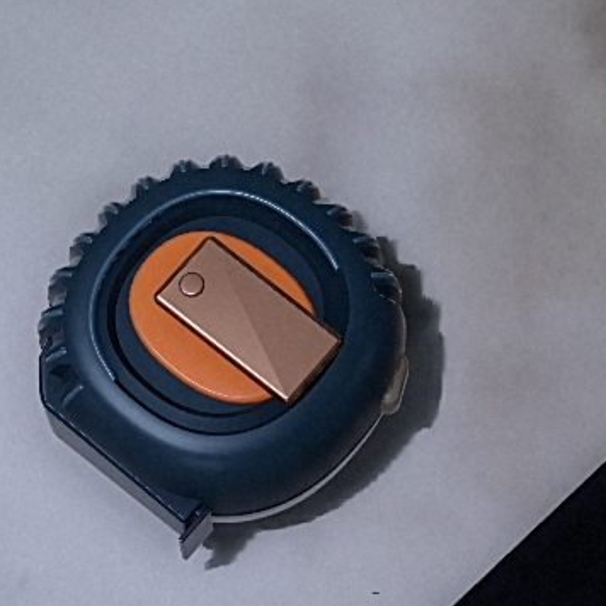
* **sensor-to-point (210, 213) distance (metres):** 0.587
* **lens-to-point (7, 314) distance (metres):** 0.618
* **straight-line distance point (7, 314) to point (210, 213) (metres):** 0.057
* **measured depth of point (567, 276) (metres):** 0.619
